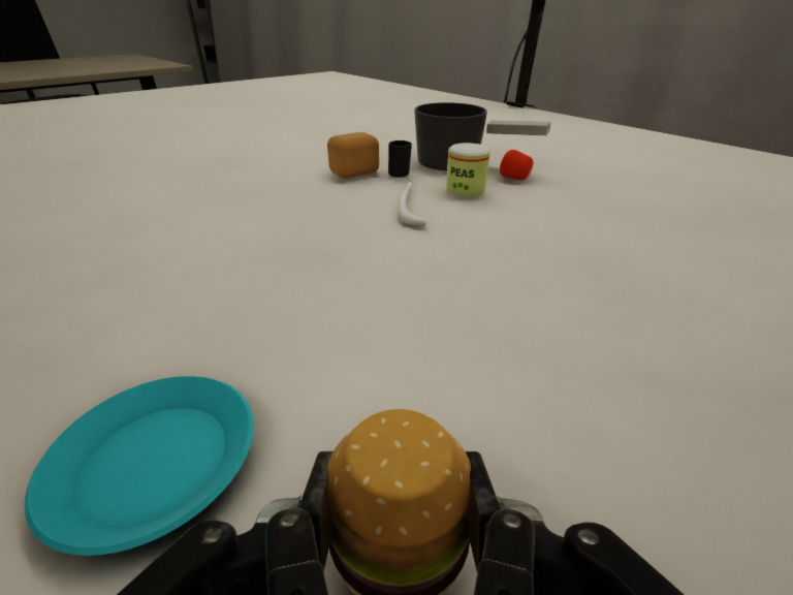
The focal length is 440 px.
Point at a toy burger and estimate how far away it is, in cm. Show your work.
Pixel: (409, 526)
Edge pixels: (328, 502), (470, 502)
Apparent span = 470 − 328 = 142 px
Physical span ≈ 4.5 cm
Distance from the camera = focal length × physical span / apparent span = 440 × 4.5 / 142 = 13.9 cm
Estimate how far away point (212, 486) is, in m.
0.194
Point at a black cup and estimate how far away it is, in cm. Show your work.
Pixel: (402, 157)
Edge pixels: (400, 140), (400, 177)
Apparent span = 177 − 140 = 37 px
Physical span ≈ 4.8 cm
Distance from the camera = focal length × physical span / apparent span = 440 × 4.8 / 37 = 57.1 cm
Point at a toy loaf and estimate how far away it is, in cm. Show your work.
Pixel: (354, 153)
Edge pixels: (328, 157), (378, 152)
Apparent span = √((378 − 328)² + (157 − 152)²) = 50 px
Physical span ≈ 6.3 cm
Distance from the camera = focal length × physical span / apparent span = 440 × 6.3 / 50 = 55.4 cm
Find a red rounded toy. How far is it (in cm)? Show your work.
Pixel: (514, 165)
Edge pixels: (502, 159), (529, 173)
Apparent span = √((529 − 502)² + (173 − 159)²) = 30 px
Physical span ≈ 3.7 cm
Distance from the camera = focal length × physical span / apparent span = 440 × 3.7 / 30 = 54.3 cm
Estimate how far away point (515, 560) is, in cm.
10.4
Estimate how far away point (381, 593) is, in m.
0.144
